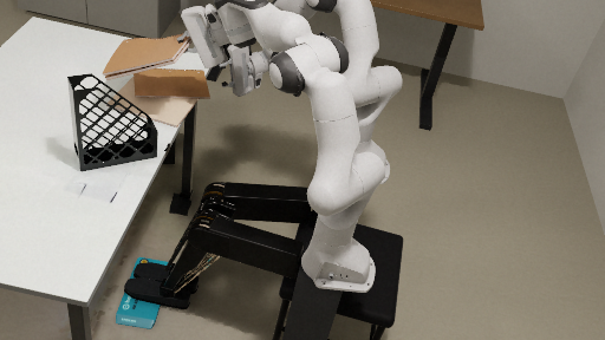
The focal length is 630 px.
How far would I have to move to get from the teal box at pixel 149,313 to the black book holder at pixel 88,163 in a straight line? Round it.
0.8 meters
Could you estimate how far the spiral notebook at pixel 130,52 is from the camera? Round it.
2.1 meters
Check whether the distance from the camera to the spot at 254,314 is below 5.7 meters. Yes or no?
yes
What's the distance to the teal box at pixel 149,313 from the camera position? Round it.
2.4 meters
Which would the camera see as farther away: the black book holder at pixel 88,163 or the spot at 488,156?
the spot at 488,156
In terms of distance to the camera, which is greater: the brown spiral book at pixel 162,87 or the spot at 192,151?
the spot at 192,151
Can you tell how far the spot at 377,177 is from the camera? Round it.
1.7 meters
